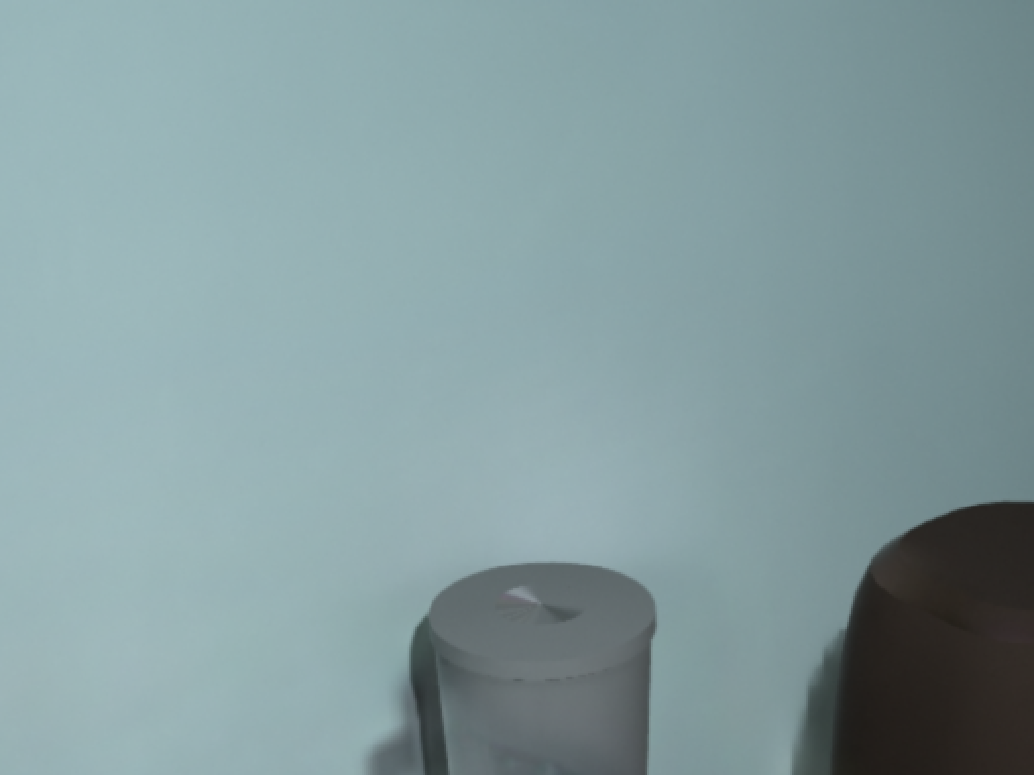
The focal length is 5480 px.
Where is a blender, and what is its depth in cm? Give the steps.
Pixel: (525, 722)
Endpoints: (442, 706), (648, 706)
Size in the image = 648 - 442 = 206 px
Real size ~ 13.5 cm
Depth = focal length * real size / size in the image = 5480 * 13.5 / 206 = 359.1 cm
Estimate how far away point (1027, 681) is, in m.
3.45
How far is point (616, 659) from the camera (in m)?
3.55
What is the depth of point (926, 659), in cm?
350.0
